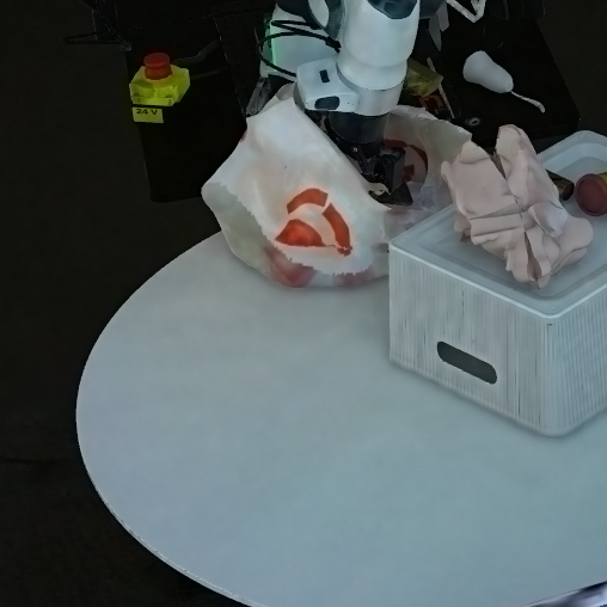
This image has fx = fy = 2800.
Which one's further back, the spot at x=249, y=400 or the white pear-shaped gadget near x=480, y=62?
white pear-shaped gadget near x=480, y=62
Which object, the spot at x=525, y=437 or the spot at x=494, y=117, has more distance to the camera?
spot at x=494, y=117
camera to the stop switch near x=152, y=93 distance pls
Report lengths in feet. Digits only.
12.8
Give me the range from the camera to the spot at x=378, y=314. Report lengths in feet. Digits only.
11.4
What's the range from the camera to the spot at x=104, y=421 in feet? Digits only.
10.9
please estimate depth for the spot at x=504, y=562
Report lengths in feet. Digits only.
10.0
